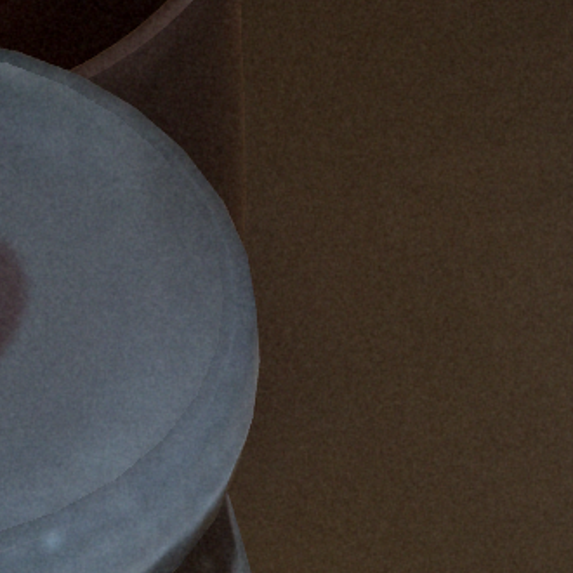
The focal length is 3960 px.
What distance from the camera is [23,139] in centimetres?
44.8

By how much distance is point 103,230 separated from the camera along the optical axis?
438 millimetres

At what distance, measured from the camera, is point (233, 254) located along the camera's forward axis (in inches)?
17.17

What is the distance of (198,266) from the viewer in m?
0.434

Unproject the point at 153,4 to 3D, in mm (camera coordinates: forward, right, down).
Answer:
(560, -19, -40)

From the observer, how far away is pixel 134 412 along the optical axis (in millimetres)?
419

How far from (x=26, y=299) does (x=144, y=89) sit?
2.63 inches

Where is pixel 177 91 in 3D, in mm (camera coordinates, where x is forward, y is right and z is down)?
(499, -14, -25)

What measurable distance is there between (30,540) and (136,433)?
0.019 meters

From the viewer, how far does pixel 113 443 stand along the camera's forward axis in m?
0.415

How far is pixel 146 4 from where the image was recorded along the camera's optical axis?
1.844 feet

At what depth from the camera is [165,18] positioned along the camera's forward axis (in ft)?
1.604

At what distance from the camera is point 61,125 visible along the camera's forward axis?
0.450m

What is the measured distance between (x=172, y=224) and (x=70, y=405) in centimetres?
2.9

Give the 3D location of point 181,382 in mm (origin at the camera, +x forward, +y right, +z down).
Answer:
(422, -11, 10)
